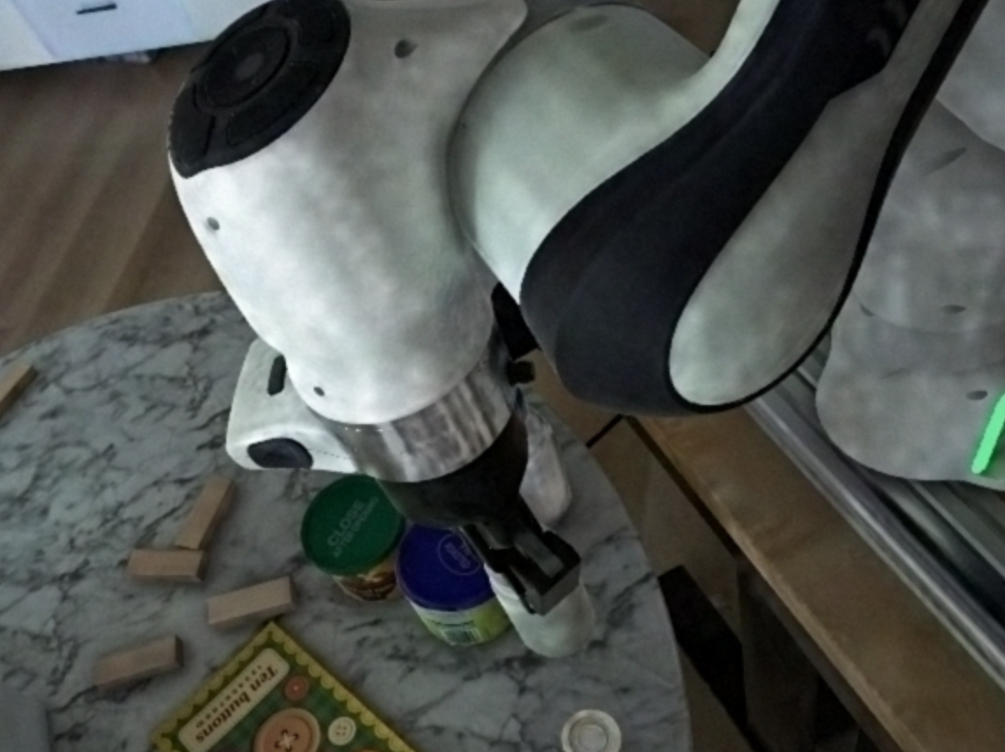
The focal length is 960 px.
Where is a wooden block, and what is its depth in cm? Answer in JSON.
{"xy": [199, 528], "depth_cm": 86.0}
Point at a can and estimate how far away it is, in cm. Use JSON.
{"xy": [493, 626], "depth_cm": 71.1}
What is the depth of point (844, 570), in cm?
69.6
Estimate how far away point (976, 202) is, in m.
0.500
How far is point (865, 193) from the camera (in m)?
0.259
